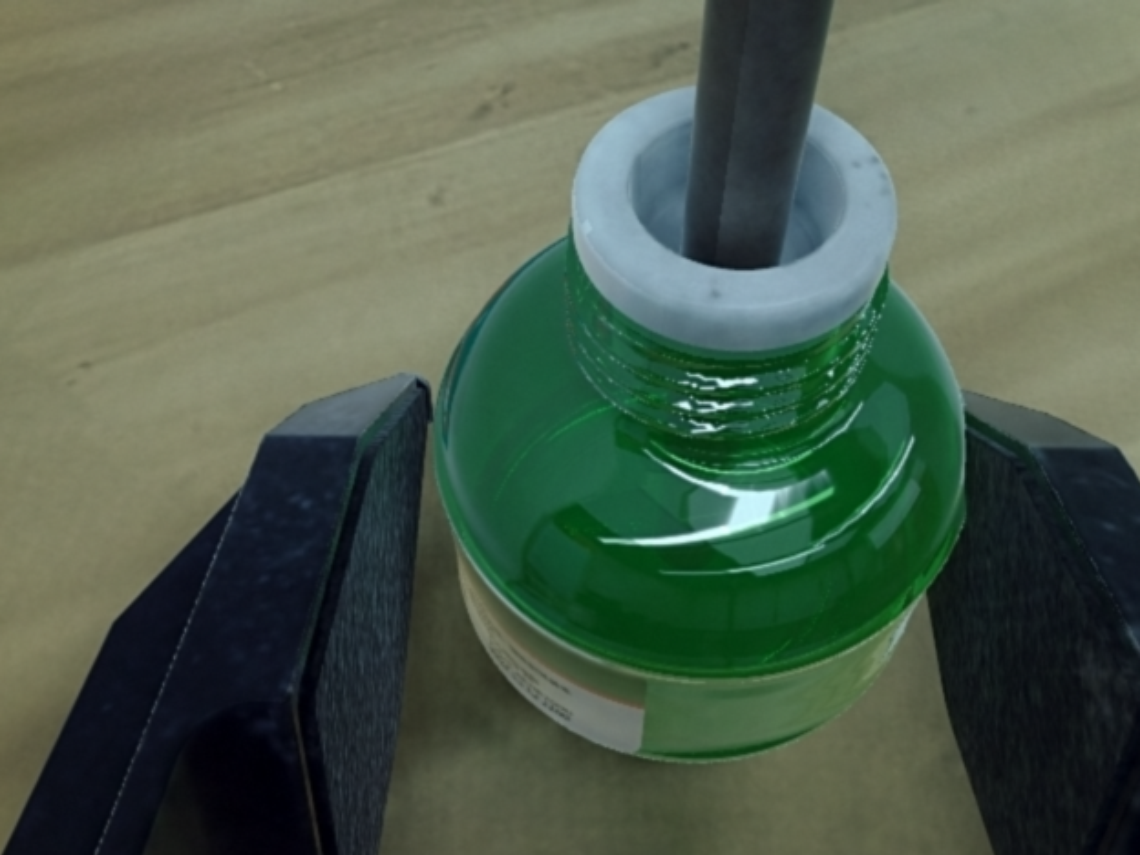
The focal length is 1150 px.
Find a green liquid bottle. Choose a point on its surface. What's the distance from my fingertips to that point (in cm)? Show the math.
Where the fingertips would meet: at (689, 401), depth ≈ 11.0 cm
Green liquid bottle: at (691, 501), depth ≈ 8.1 cm
Ahead = object depth - fingertip depth = 8.1 - 11.0 = -2.9 cm
Right of the fingertips ≈ -0.1 cm
Down from the fingertips ≈ 0.8 cm
Total distance = √(ahead² + right² + down²) = √((-2.9)² + (-0.1)² + 0.8²) = 3.0 cm
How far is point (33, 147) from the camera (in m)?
0.153
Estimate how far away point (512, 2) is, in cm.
17.8
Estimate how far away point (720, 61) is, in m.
0.063
